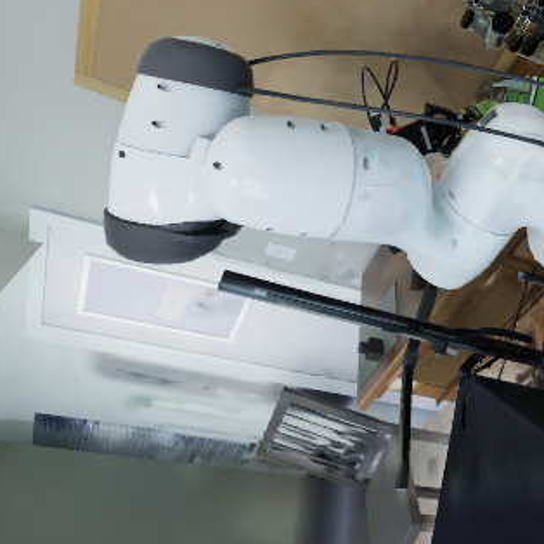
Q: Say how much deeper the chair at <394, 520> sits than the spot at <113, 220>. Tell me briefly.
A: Depth difference is 62.5 inches.
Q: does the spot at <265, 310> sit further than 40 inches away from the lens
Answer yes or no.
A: yes
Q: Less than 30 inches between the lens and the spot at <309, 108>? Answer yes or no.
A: no
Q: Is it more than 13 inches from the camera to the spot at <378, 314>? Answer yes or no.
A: yes
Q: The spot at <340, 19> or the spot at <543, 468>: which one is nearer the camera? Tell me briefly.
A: The spot at <543, 468> sits closer.
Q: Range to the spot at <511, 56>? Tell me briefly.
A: The camera is 34.5 inches from the spot at <511, 56>.
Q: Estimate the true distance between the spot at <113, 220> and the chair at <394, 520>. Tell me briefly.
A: They're about 78.1 inches apart.
